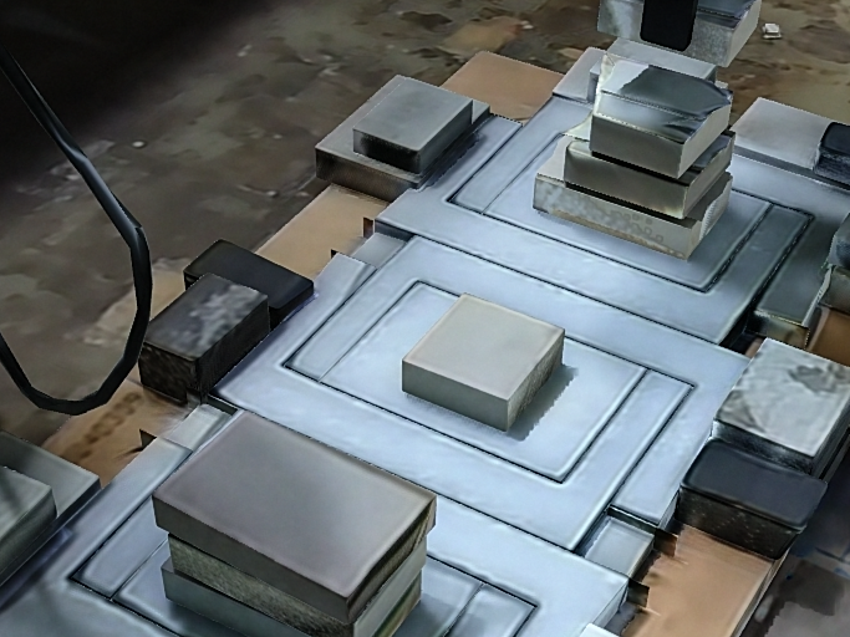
camera-to-grey block seen at <248, 489> distance ... 521mm
true length of the grey block seen at <248, 489> ... 84mm
